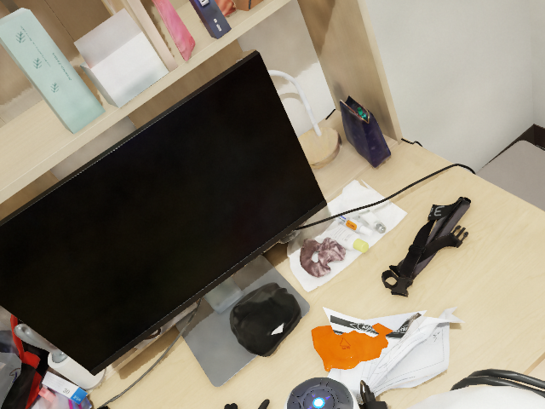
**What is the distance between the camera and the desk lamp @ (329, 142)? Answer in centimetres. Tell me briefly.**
Approximately 133.1 centimeters.

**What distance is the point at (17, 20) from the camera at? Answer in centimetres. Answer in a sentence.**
It's 76.4 centimeters away.

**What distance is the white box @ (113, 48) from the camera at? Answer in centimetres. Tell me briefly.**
83.2 centimeters, roughly.

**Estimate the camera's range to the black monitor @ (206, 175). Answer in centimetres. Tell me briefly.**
Close to 85.2 centimeters.

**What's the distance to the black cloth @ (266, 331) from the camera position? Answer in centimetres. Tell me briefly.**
99.9 centimeters from the camera.

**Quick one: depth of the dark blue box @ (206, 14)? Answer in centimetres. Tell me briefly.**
Looks like 88.4 centimeters.

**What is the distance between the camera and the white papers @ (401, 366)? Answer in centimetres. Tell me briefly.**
Close to 88.9 centimeters.

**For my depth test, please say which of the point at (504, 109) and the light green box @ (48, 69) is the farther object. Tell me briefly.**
the point at (504, 109)

